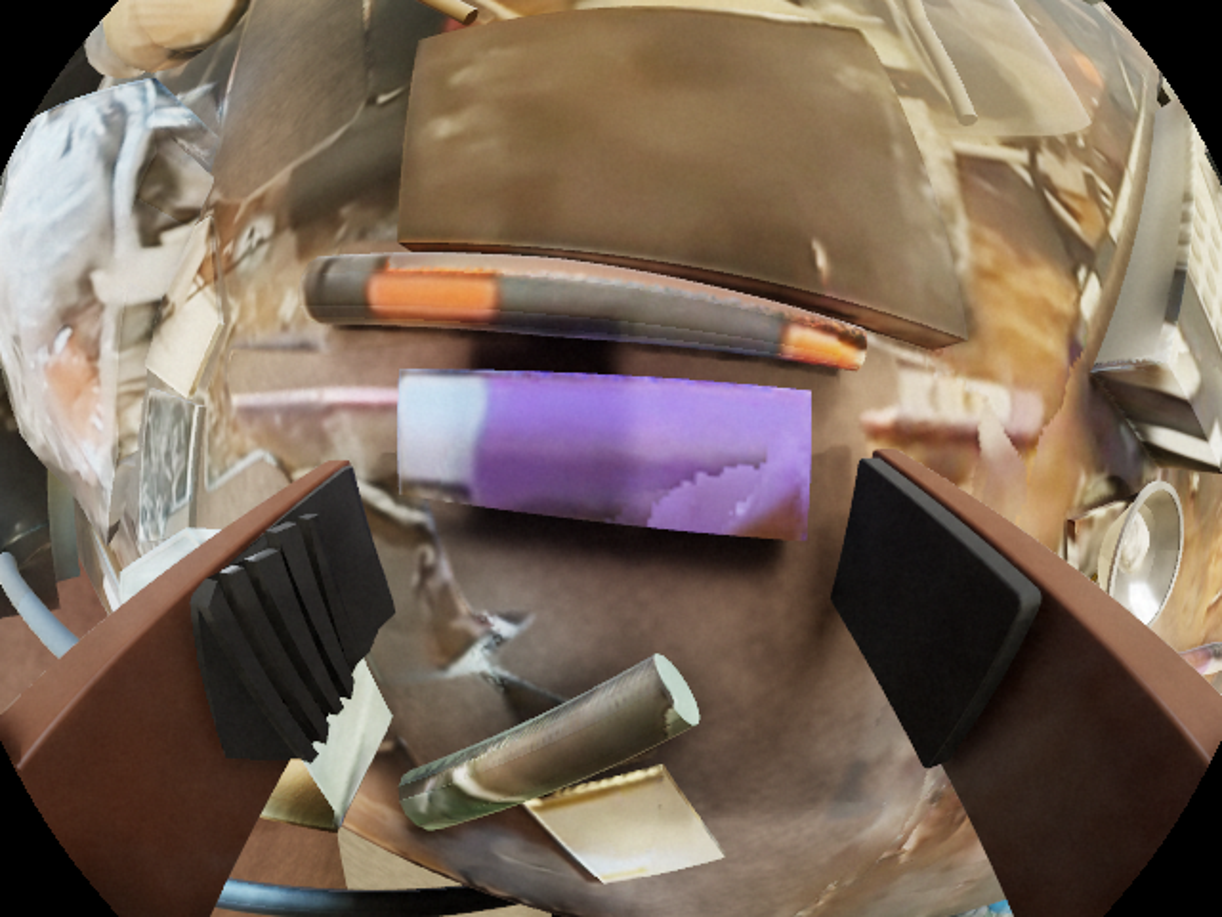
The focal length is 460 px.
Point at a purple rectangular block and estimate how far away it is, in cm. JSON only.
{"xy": [487, 440], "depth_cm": 7.1}
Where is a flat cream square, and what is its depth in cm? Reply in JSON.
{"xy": [615, 826], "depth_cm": 8.1}
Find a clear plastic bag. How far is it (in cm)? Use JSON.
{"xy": [167, 178], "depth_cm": 6.9}
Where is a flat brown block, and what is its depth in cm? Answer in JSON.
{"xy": [657, 157], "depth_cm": 6.3}
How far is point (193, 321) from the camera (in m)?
0.09
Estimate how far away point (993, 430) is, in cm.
6.9
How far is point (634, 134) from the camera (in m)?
0.06
